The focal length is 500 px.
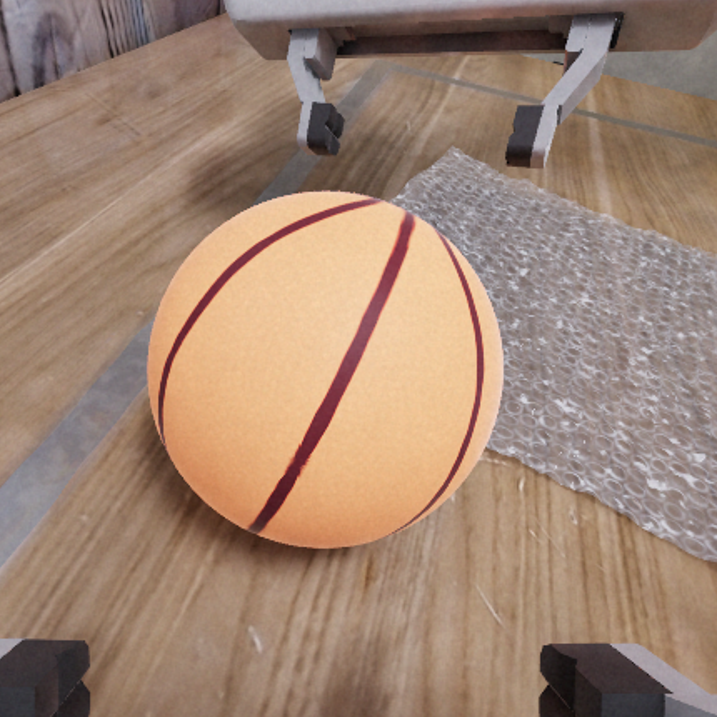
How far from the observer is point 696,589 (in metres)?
0.211

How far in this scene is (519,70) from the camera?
0.796 metres

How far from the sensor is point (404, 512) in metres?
0.136

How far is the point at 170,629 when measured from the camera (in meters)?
0.150

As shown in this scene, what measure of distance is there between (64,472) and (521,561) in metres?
0.189

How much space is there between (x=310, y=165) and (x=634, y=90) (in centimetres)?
60.3

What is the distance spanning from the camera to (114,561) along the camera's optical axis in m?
0.162

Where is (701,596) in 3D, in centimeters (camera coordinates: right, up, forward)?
(13.5, -9.9, 20.9)

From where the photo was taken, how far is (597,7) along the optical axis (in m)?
0.203

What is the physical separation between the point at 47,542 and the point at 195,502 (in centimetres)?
5.5

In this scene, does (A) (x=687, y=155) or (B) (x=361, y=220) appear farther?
(A) (x=687, y=155)

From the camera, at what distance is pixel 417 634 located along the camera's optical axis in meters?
0.169

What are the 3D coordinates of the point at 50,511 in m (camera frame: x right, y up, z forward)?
(-0.119, -0.060, 0.169)

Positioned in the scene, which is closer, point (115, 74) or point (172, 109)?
point (172, 109)

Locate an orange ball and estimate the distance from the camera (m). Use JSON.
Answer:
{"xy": [309, 317], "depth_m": 0.117}

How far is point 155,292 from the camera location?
0.911 ft

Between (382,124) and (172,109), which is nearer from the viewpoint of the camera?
(172,109)

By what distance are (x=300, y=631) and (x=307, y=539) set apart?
4.9 centimetres
